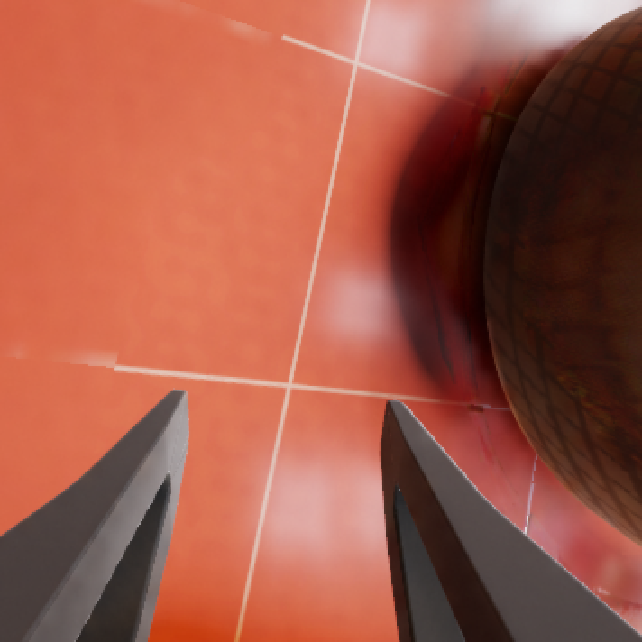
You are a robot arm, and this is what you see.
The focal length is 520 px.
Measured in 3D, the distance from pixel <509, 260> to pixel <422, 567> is 0.425 metres.
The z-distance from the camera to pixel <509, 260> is 0.481 metres.
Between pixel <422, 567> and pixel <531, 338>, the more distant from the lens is pixel <531, 338>.
